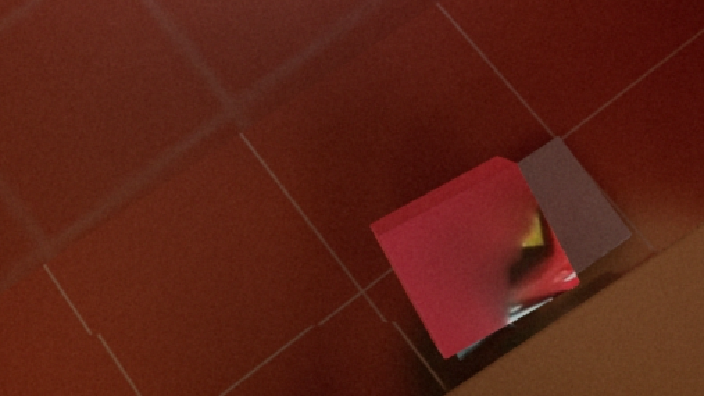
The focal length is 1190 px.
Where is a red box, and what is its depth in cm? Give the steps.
Location: (495, 238)
Opposite edges: (405, 293), (544, 216)
Span in pixels = sqrt((544 - 405)^2 + (293 - 216)^2) = 159 px
True span: about 17.5 cm
Depth = focal length * true span / span in pixels = 1190 * 17.5 / 159 = 131.0 cm
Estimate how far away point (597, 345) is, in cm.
66.5
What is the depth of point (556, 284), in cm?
132.7
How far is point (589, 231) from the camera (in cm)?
140.6
